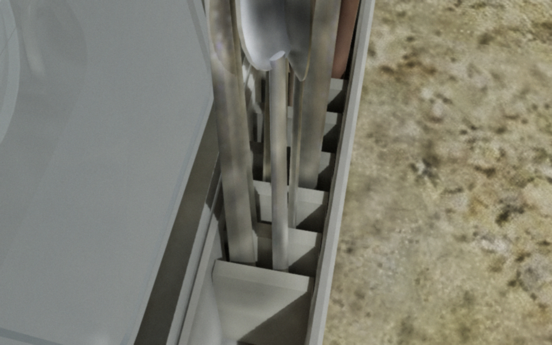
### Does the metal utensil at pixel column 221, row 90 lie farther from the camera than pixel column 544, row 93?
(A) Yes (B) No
(B)

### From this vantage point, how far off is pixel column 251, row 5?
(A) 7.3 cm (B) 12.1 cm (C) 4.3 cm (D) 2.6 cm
(B)

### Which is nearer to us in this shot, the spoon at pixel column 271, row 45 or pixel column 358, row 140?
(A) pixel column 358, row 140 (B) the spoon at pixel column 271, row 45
(B)

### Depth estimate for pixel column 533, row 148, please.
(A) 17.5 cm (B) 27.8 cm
(B)

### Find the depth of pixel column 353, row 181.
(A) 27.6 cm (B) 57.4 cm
(A)

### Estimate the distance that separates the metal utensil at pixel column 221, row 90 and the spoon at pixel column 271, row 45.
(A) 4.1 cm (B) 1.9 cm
(B)

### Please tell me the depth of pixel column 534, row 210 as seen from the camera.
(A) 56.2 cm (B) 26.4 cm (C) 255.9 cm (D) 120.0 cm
(B)

